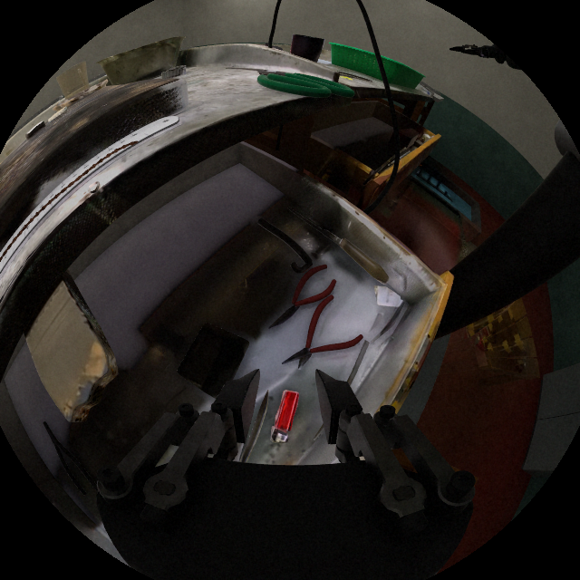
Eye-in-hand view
- What's the front-to-back distance from the ruler near (149, 131) to the point at (170, 288), relative to the camera, in mm?
- 184 mm
- What's the front-to-back distance from the tan block near (75, 343) to the black block near (220, 363), relative to the camera, in mm?
- 187 mm
- What's the front-to-back distance from the red lighter near (285, 410) to the point at (438, 355), relative to the camera, in mm?
- 449 mm
- What's the front-to-back distance from the dark board near (119, 120) to the point at (225, 215), relative to the camera, in mm?
- 263 mm
- What's the front-to-back distance from the red pliers near (304, 355) to the point at (315, 277), relative to the camera, in mm?
- 52 mm
- How much distance separates the camera from the point at (156, 348), in mm?
- 251 mm
- Depth reading at the point at (175, 196), in mm?
- 335 mm
- Are the camera and the point at (256, 433) separated by more than 100 mm? (Y/N)
- Y
